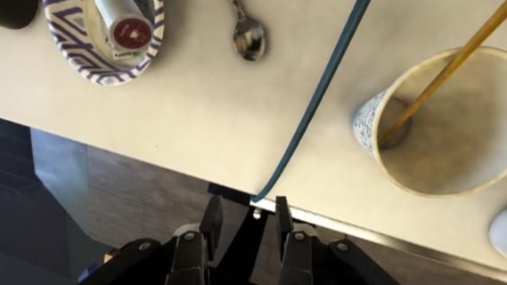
With respect to the gripper, is the coffee pod located on the left or on the right? Answer: I'm going with left.
What's nearer the fingertips, point (224, 108) or the metal spoon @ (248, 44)? Answer: Point (224, 108) is nearer.
How far must you still advance to be level with point (502, 272)? Answer: About 3.7 inches.
Give the up/down error between the gripper's forward axis and the coffee pod, measured in the wrist camera view. Answer: 5.5 inches up relative to the gripper axis.
